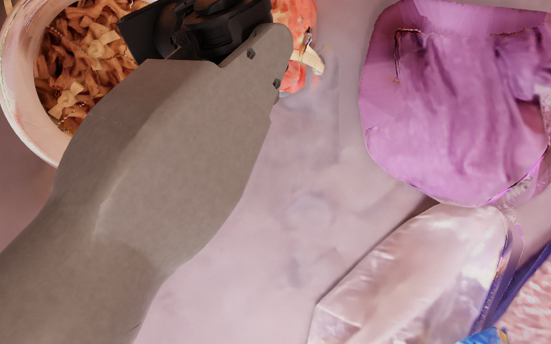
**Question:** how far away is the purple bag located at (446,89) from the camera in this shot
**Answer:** 100.7 centimeters.

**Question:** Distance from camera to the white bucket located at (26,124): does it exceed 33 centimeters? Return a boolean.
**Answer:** True

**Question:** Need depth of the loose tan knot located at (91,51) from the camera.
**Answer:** 73.7 centimeters.

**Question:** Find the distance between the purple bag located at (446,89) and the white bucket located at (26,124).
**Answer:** 81.2 centimeters.

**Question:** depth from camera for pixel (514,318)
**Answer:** 136.9 centimeters.

